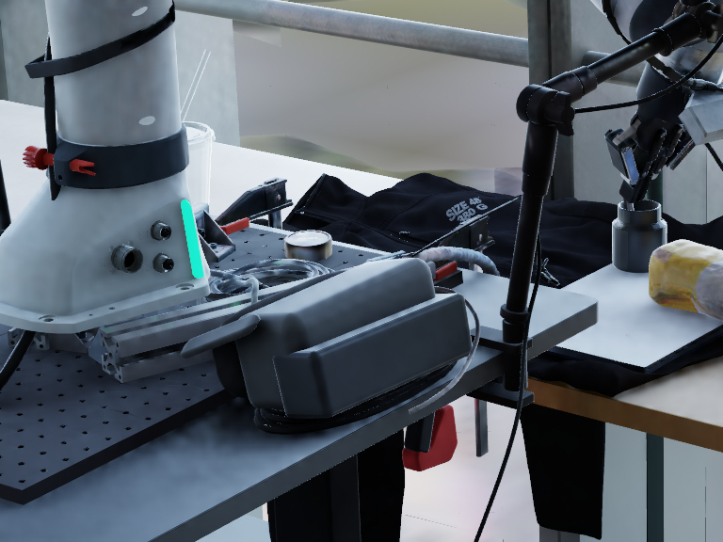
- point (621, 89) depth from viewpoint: 3.16 m
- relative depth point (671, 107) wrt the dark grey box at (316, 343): 0.54 m
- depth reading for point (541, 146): 2.23 m
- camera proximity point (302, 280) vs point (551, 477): Point (302, 280)
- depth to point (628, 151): 2.69 m
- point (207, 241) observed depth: 2.58 m
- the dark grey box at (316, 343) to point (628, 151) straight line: 0.67 m
